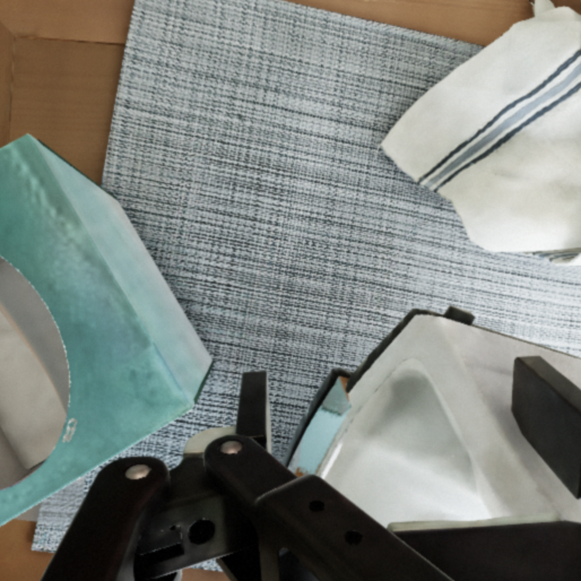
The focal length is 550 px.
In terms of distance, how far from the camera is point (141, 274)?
0.238m

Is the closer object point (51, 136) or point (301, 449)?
point (301, 449)

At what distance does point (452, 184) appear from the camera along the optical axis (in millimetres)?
304

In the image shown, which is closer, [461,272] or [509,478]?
[509,478]

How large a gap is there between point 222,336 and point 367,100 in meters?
0.165

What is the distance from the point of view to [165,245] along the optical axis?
31.2 cm

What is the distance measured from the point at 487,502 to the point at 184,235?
214mm

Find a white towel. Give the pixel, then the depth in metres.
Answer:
[574,85], 0.296 metres

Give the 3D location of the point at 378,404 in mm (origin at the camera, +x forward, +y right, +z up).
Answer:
(198, 31, -41)

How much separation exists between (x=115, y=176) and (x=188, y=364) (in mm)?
141

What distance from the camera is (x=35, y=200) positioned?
0.581 feet

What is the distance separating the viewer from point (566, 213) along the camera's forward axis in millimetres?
300

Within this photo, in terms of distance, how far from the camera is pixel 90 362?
17.8 cm

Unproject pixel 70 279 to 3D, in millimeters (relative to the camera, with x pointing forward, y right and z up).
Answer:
(178, -71, 3)

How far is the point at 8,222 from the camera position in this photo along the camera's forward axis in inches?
6.94

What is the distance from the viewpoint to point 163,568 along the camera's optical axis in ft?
0.359

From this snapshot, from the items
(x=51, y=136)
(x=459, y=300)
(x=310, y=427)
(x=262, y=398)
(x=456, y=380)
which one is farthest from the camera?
(x=459, y=300)

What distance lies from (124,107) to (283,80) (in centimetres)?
9.3
